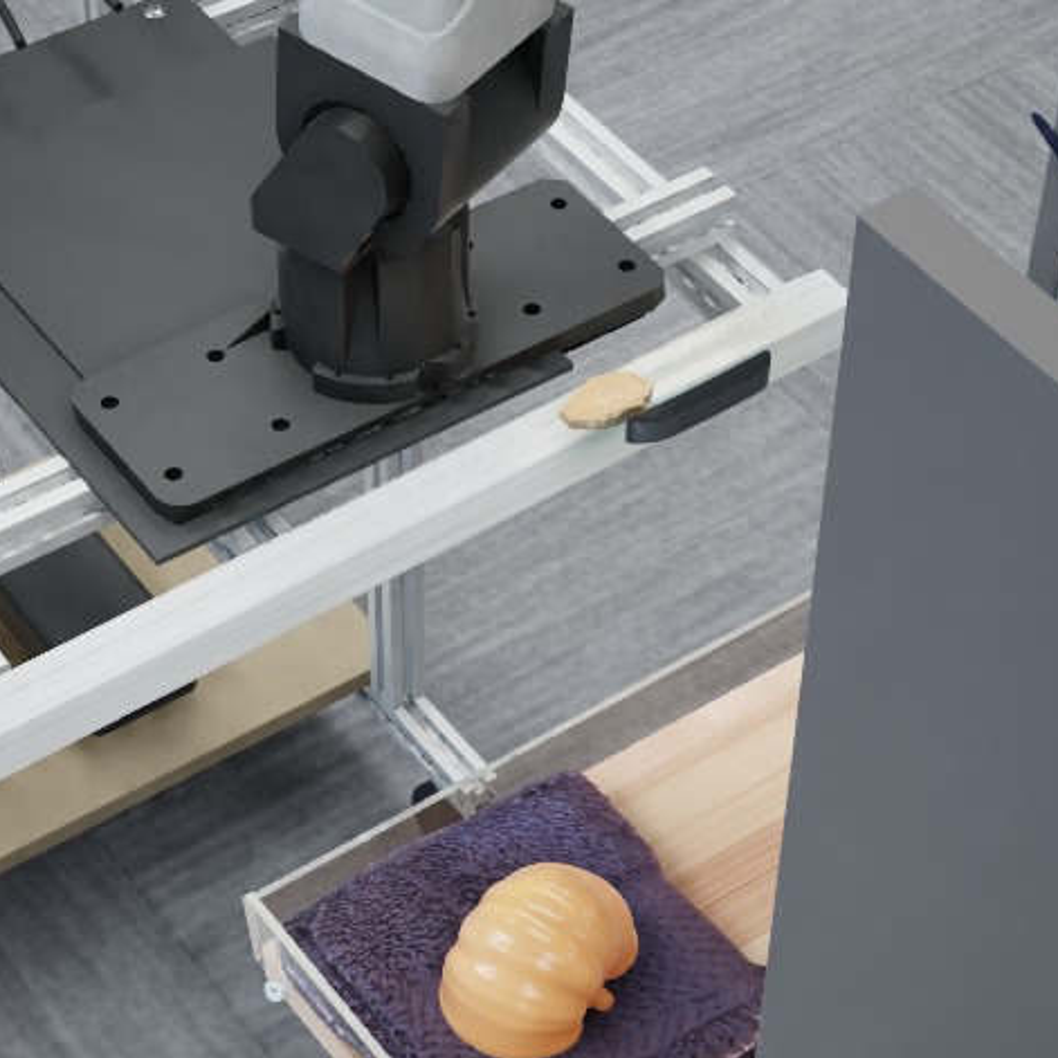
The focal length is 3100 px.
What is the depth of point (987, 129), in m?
2.018
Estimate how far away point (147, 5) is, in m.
1.173
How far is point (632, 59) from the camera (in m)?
2.053
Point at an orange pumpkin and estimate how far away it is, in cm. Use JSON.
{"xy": [520, 946], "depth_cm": 83.9}
